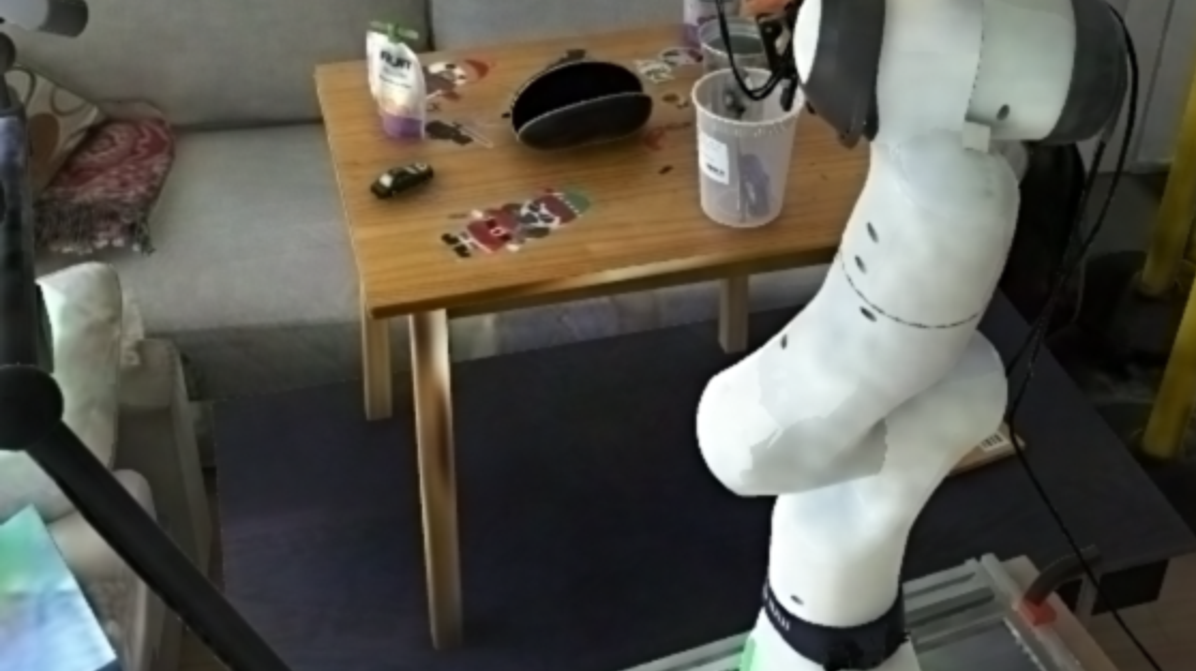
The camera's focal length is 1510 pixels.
**What's the real length of the black glasses case at (603,114), longest dimension in centimetres? Write numbers in words.**
seventeen centimetres

**Give me the direct distance from the barrier post at (1137,305) to the black glasses case at (603,114). [centimetres] Write numbers in words.**
one hundred sixty-four centimetres

**Identify the one closer to the camera: the black glasses case at (603,114) or the barrier post at (1137,305).**
the black glasses case

